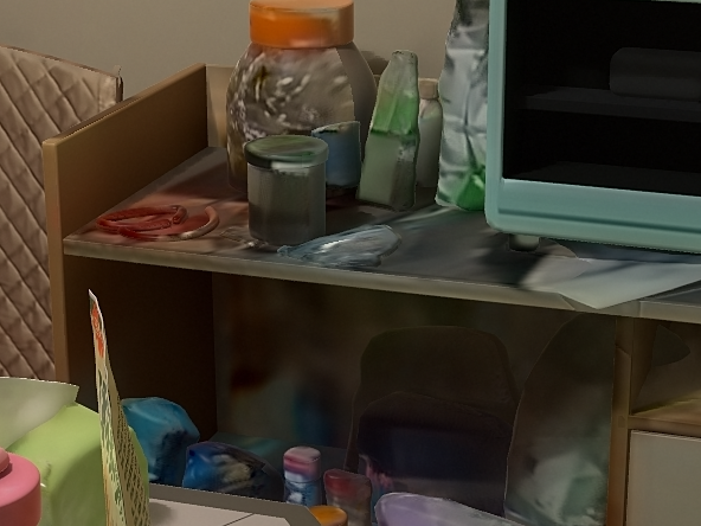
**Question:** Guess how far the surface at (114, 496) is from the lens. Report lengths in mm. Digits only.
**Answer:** 919

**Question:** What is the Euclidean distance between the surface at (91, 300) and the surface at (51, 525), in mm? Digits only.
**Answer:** 194

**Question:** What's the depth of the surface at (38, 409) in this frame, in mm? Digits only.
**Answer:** 1191

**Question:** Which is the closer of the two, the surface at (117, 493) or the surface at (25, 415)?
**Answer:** surface at (117, 493)

